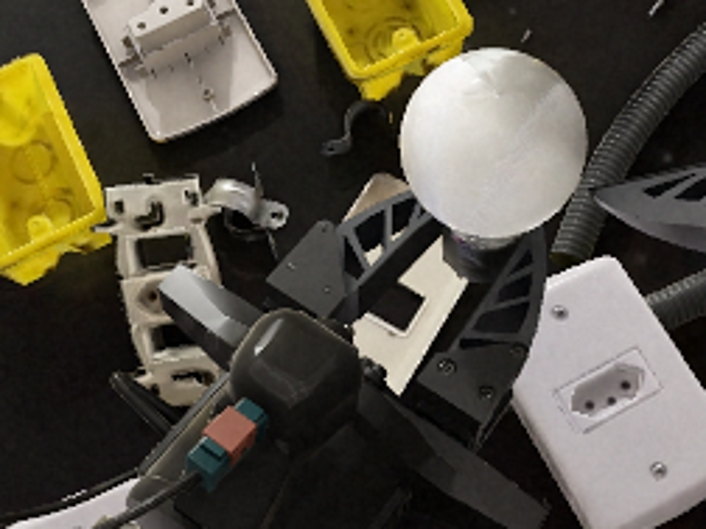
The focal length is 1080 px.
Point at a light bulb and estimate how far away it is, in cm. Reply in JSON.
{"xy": [514, 163], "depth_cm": 31.6}
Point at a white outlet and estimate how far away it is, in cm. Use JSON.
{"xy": [603, 362], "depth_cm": 48.2}
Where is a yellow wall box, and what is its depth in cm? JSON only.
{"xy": [413, 18], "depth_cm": 61.1}
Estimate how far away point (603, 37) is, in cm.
60.0
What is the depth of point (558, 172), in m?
0.323
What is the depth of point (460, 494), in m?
0.334
